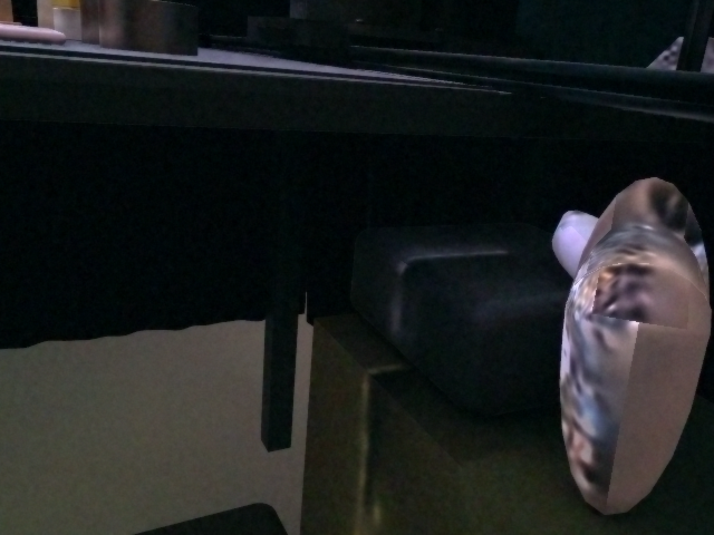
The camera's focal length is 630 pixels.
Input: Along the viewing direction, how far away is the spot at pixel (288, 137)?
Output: 1.068 metres
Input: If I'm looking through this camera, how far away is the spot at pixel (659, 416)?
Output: 0.248 metres
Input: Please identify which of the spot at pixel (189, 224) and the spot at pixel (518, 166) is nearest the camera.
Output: the spot at pixel (518, 166)
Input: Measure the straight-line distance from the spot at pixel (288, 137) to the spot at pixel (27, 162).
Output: 0.403 metres
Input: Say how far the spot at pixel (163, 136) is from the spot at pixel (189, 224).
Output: 0.156 metres
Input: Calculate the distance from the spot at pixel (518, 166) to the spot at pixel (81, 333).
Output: 0.852 metres
